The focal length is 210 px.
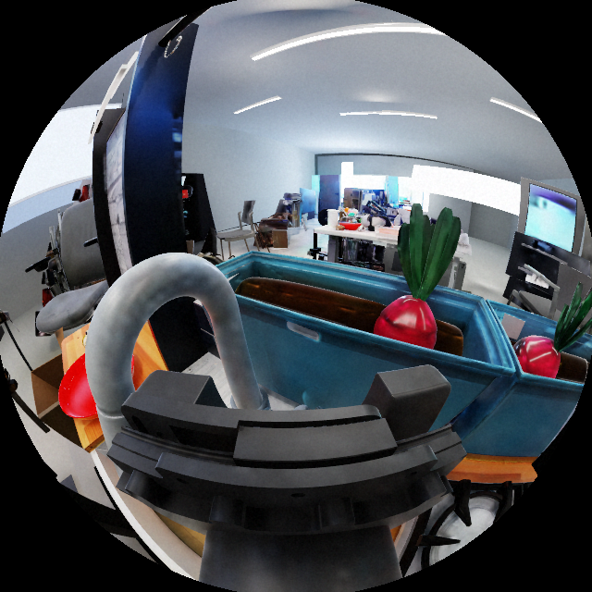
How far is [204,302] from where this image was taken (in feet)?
0.33

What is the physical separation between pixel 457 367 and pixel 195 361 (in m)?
0.34

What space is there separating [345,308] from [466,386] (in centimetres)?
11.3

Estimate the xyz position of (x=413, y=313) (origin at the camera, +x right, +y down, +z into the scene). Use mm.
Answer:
(82, 12, 129)

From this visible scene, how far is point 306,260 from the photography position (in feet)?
0.71

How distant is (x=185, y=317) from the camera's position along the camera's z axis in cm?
27.2

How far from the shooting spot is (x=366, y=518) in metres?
0.02

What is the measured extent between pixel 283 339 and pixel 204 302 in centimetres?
6.8

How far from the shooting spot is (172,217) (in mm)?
217

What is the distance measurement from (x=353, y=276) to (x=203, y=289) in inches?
5.62

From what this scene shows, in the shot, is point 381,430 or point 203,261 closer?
point 381,430

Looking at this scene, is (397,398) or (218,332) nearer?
(397,398)

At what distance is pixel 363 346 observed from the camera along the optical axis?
11.5 cm

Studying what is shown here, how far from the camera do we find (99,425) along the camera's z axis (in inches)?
6.20

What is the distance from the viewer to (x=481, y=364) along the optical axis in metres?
0.07

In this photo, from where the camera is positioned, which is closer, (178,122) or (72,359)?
(178,122)

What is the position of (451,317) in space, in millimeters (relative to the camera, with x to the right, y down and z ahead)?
(143, 20, 153)
